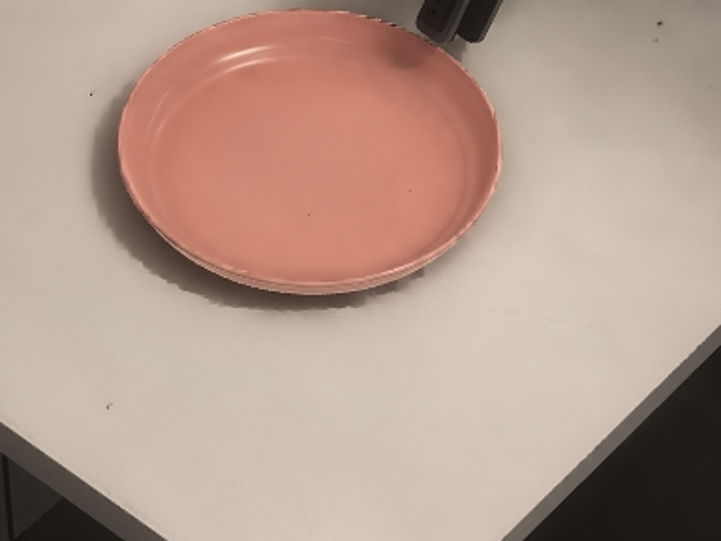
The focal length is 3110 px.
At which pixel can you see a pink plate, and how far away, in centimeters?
(380, 160), 163.2 centimeters

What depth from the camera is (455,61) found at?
165.3 centimetres

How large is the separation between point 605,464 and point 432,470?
983mm

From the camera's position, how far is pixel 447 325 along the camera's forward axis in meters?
1.56

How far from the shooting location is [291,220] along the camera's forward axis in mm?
1601

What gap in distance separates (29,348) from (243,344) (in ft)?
0.35

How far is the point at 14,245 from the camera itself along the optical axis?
1.59 meters

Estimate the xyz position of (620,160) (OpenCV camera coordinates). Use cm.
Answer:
(13.8, -5.8, 164.6)

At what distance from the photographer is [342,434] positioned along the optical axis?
4.964 ft

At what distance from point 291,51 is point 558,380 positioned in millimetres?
259

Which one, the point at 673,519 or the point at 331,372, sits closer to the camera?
the point at 331,372

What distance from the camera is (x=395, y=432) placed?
4.971ft

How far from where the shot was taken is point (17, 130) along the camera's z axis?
164.3 centimetres

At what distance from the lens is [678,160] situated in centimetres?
164.8

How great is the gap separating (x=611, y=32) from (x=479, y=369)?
258 millimetres

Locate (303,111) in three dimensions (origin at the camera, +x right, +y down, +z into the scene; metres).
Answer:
(-0.031, -0.085, 1.654)

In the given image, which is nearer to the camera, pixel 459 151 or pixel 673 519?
pixel 459 151
